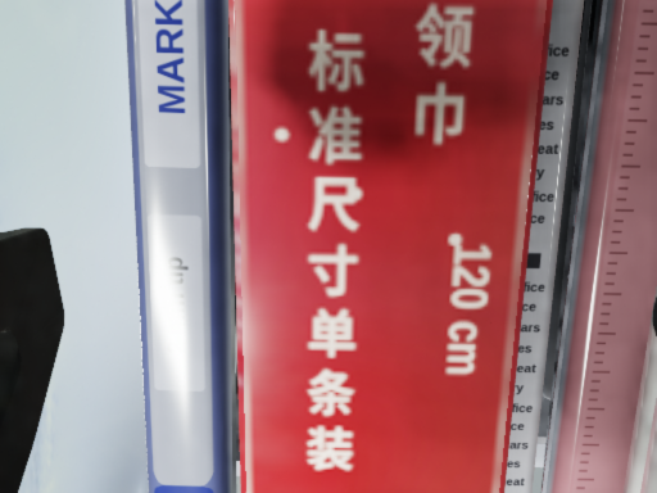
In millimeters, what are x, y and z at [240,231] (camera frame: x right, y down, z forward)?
(-18, -3, 158)

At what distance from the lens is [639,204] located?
172 millimetres

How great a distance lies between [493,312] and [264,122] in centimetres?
6.2

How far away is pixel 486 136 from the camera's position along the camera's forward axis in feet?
0.497

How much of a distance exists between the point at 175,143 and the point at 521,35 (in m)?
0.075

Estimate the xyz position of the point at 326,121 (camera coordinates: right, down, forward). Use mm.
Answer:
(0, -24, 151)

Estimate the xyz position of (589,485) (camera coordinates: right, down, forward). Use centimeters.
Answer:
(6.6, 6.0, 19.5)

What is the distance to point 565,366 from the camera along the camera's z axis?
7.47 inches

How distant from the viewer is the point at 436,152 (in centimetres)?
15.3

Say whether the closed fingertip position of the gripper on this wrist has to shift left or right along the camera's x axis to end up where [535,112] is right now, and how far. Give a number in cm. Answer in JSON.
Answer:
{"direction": "right", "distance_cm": 3.6}

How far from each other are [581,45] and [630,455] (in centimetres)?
10.1

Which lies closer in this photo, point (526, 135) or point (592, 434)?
point (526, 135)

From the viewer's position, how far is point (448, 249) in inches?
6.26

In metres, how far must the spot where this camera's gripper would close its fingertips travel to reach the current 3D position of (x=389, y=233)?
0.059

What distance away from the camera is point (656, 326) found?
10.1 centimetres

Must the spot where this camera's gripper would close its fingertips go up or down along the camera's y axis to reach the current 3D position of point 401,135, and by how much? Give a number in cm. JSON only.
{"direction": "up", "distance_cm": 2.5}

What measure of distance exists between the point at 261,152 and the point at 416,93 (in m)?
0.032

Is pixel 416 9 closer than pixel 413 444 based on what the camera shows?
Yes

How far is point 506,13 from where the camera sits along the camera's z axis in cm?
14.4

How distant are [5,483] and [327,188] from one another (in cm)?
8.7

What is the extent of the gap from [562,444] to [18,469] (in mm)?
144

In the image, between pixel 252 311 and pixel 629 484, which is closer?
pixel 252 311

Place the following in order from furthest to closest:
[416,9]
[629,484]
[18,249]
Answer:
1. [629,484]
2. [416,9]
3. [18,249]

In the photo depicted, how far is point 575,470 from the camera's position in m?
0.194

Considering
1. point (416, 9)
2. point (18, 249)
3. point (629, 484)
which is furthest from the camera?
point (629, 484)

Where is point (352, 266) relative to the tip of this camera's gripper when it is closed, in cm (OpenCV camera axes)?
(0.1, 0.1, 6.1)

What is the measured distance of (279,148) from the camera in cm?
15.3
